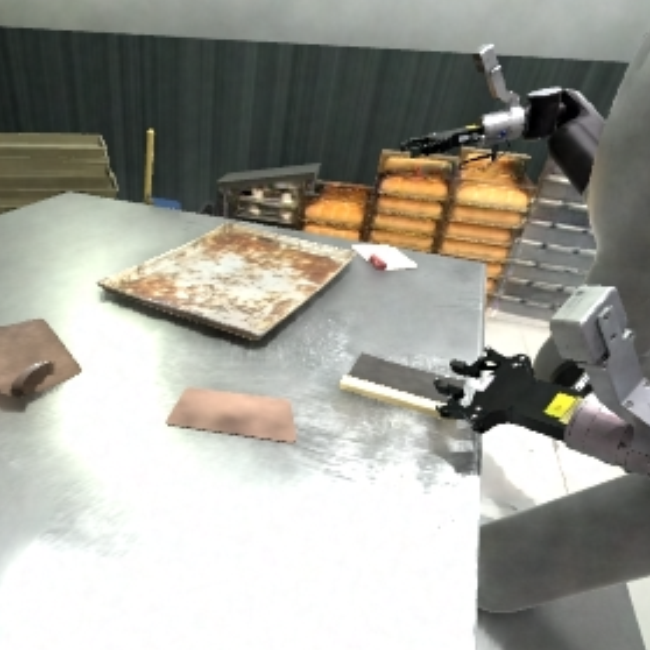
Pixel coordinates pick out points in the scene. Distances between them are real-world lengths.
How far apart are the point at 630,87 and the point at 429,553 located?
1.930ft

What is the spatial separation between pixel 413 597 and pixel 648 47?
658 millimetres

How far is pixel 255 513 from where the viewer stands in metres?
0.453

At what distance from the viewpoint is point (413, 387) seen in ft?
2.352

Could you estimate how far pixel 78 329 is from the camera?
717 mm

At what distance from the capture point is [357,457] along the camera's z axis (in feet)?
1.846

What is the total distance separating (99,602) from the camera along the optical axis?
0.328 metres

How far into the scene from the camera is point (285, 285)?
989 mm

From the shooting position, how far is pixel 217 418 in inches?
22.68

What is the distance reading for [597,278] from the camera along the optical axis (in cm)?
82.2

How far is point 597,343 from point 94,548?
425 mm

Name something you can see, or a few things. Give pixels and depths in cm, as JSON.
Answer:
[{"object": "pinkish-brown scraper", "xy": [245, 411], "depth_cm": 59.9}, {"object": "stained baking tray", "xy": [255, 292], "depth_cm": 93.7}]

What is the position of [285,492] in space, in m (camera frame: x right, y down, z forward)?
(-0.046, 0.177, 0.488)

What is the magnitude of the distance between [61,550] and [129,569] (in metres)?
0.064

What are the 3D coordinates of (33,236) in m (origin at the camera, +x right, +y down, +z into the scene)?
(-0.654, -0.184, 1.051)
